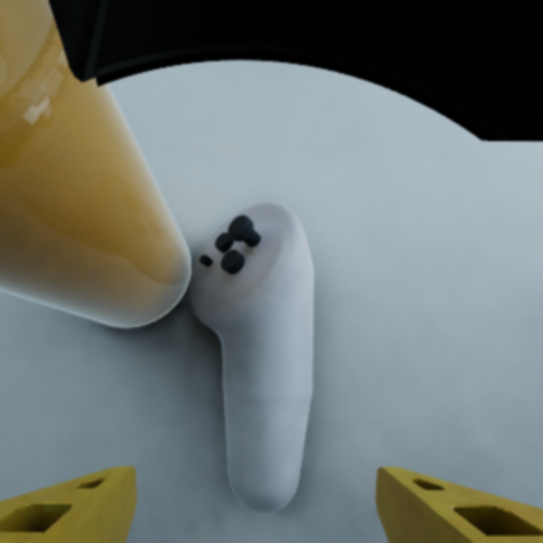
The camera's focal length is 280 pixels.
### How far is the white hand controller at (247, 266) displaced vertically from the end effector's aim, in the end effector frame?
5.7 centimeters up

### Left/right offset of the white hand controller at (247, 266) with respect to the end effector?
0.1 centimeters left

### Which way must you shift to be aligned with the surface at (299, 249): left or right?
Right

